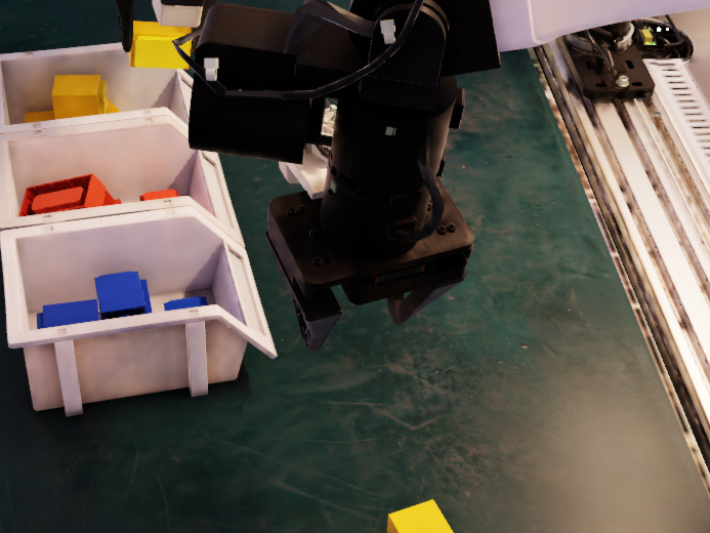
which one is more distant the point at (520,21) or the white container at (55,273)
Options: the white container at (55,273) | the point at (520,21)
the white container at (55,273)
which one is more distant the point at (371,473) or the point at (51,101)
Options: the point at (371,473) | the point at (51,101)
the point at (51,101)
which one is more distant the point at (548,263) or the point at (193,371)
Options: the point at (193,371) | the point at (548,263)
the point at (548,263)
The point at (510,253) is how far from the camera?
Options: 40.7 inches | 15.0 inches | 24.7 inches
40.7 inches
